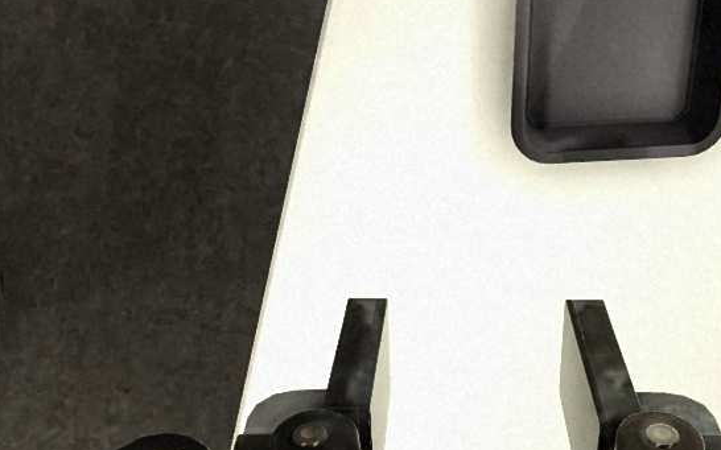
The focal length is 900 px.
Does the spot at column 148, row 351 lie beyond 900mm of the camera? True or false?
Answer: True
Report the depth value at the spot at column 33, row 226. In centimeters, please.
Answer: I'd estimate 131.6cm.
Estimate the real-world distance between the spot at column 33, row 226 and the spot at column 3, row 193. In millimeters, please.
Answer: Best guess: 60mm.
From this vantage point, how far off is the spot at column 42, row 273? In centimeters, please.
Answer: 134.5cm from the camera.
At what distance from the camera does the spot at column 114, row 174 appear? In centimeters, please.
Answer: Maybe 129.5cm.
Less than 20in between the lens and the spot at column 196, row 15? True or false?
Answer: False
